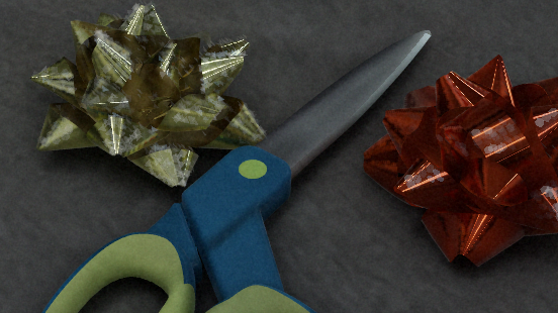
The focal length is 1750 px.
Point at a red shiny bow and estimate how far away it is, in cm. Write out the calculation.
Pixel: (519, 144)
Opposite edges: (447, 74), (513, 243)
Apparent size = √((513 − 447)² + (243 − 74)²) = 181 px
Actual size ≈ 5.2 cm
Distance = focal length × actual size / apparent size = 1750 × 5.2 / 181 = 50.3 cm
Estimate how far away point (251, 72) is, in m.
0.55
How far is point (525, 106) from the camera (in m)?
0.51
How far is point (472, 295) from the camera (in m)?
0.48
